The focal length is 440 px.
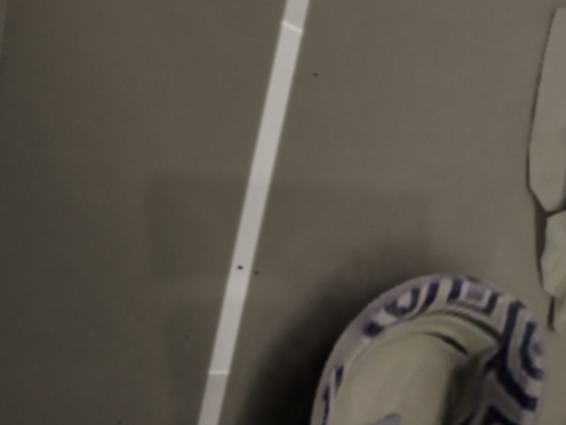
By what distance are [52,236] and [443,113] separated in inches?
5.91

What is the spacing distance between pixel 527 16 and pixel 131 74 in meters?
0.18

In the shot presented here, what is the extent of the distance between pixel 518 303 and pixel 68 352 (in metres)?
0.17

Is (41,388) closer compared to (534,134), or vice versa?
(41,388)

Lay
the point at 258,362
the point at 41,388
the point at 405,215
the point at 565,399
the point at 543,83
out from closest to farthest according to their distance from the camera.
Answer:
the point at 41,388 → the point at 258,362 → the point at 405,215 → the point at 543,83 → the point at 565,399

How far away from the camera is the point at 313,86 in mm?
159

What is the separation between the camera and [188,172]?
0.14m

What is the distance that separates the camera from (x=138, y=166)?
0.454 ft

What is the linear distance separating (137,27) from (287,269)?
0.284 ft

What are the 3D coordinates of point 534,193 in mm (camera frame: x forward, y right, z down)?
(220, 135, -11)

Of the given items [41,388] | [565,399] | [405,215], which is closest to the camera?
[41,388]

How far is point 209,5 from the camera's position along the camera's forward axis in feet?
0.46

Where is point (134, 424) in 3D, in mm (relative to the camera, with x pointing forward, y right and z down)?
(148, -48, 70)

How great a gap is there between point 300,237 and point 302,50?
0.209ft

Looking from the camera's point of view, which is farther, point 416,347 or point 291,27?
point 416,347

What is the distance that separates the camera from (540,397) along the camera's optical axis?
0.18m

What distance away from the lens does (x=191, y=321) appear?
15.1 cm

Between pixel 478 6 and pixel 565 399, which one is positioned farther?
pixel 565 399

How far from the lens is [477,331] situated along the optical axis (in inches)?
7.33

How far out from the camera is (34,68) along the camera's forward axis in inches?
4.95

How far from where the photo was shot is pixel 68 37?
128 mm

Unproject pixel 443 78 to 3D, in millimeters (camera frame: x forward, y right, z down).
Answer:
(184, 68, -56)
